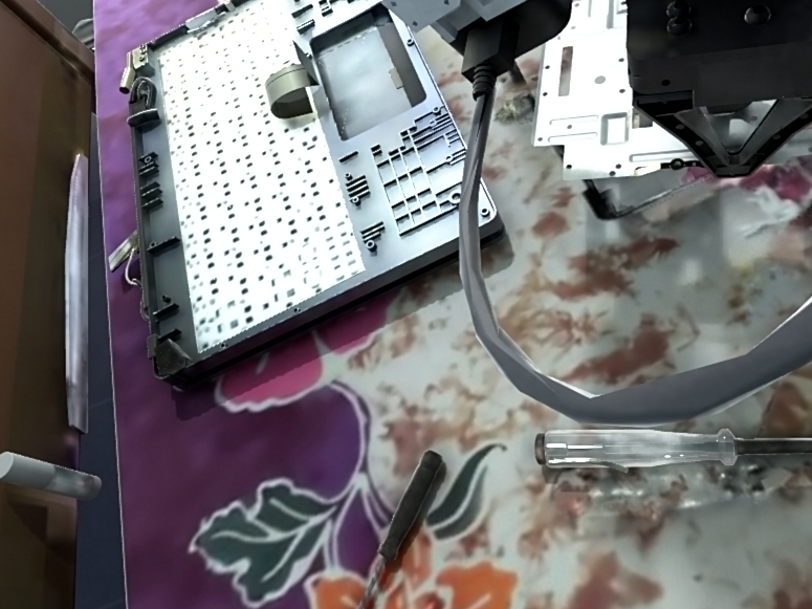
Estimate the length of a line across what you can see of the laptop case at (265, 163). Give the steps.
True size ≈ 21.5 cm
Edge pixels: (137, 225), (435, 82)
Apparent size = √((435 - 137)² + (225 - 82)²) = 331 px
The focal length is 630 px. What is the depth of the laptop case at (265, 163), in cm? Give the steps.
Distance from the camera = focal length × true size / apparent size = 630 × 21.5 / 331 = 40.9 cm
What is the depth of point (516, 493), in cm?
29.1
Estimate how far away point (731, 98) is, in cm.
17.3
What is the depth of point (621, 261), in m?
0.327
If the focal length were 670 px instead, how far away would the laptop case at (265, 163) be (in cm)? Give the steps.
Distance from the camera = focal length × true size / apparent size = 670 × 21.5 / 331 = 43.5 cm
